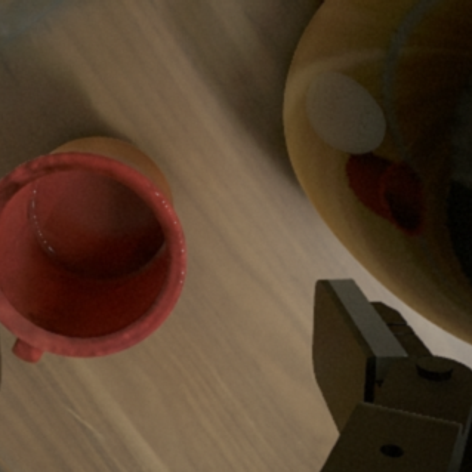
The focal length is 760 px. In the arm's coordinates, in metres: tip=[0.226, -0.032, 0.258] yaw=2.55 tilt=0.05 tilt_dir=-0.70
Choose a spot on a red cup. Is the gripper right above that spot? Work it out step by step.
Red cup: pixel (110, 241)
Where the gripper would land: (178, 130)
Error right in the image ~ -0.038 m
Error up in the image ~ -0.059 m
Image right, in the arm's axes = (cos(yaw), sin(yaw)) = (cos(2.55), sin(2.55)) = (-0.830, 0.558)
Image up, in the arm's axes = (-sin(yaw), cos(yaw)) = (-0.558, -0.830)
Move = error right * image right + error up * image up = -0.038 * (-0.830, 0.558) + (-0.059) * (-0.558, -0.830) = (0.064, 0.028) m
New position = tip + move = (0.226, -0.032) + (0.064, 0.028) = (0.290, -0.004) m
Length of the move = sqrt(0.064**2 + 0.028**2) = 0.070 m
Lined up (within 0.02 m)? 0.070 >= 0.02, so no
